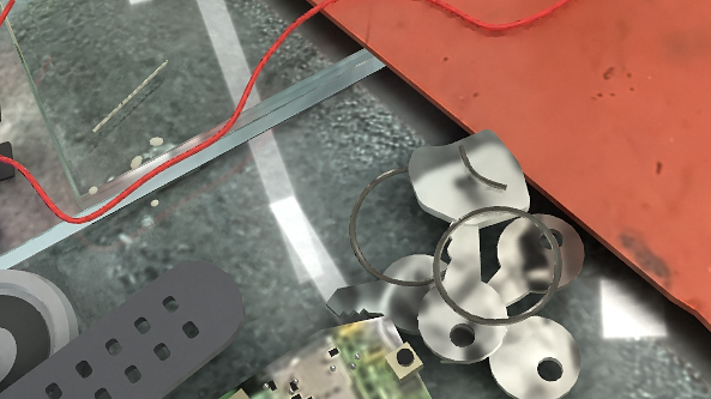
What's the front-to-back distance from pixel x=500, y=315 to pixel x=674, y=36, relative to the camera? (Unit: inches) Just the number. 1.3
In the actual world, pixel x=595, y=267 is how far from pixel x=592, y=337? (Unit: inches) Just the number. 0.7
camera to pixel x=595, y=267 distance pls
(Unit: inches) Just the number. 7.6
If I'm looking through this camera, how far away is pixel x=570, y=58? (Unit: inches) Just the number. 8.2
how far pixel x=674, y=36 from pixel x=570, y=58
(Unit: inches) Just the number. 1.1
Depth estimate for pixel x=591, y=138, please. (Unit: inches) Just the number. 7.7
